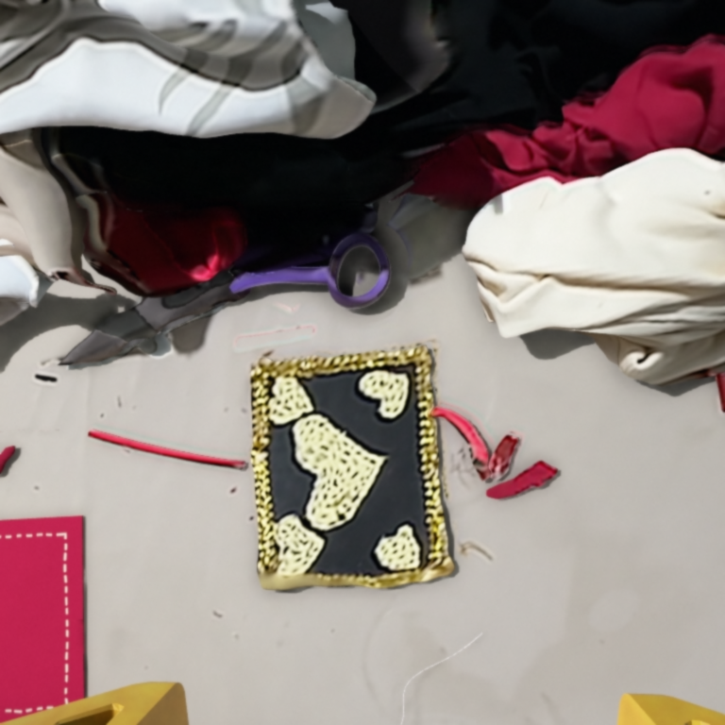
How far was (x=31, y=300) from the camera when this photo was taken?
32.0cm

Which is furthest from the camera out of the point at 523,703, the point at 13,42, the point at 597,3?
the point at 523,703

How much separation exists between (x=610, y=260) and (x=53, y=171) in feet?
0.841

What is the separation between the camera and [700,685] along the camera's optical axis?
0.340 m

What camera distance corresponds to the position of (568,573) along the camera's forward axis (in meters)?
0.350

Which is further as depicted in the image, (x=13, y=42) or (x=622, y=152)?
(x=622, y=152)

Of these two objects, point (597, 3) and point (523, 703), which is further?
point (523, 703)

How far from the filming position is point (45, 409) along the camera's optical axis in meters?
0.375

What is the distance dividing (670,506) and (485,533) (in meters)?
0.097

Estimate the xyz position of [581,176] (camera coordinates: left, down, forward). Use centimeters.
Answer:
(-11.0, -9.4, 33.8)

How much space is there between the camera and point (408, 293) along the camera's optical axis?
371 millimetres

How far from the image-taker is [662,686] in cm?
34.1

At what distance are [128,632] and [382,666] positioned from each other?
13.6 centimetres

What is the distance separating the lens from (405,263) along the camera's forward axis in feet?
1.225

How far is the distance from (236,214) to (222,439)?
120 millimetres

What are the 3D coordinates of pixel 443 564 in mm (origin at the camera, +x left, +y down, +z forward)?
(-42, 104, 349)

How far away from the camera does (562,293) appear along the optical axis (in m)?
0.320
